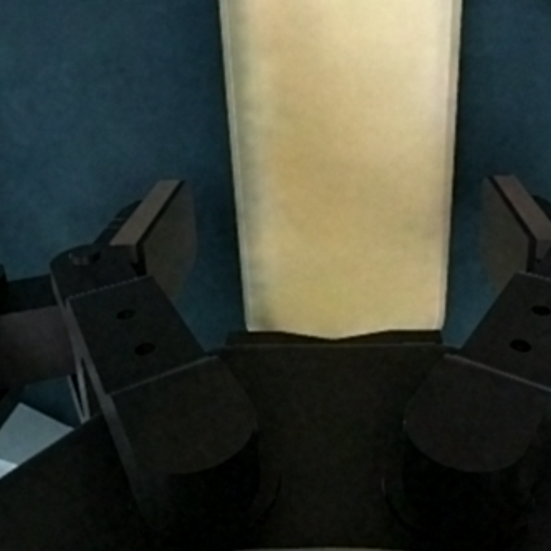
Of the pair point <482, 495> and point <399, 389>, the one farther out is point <399, 389>.
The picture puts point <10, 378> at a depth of 11.6cm.
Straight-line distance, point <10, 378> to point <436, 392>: 7.8cm.
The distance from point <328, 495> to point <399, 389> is 1.8cm.
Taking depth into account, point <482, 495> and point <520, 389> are 1.2cm apart.
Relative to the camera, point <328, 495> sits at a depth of 6.8cm.
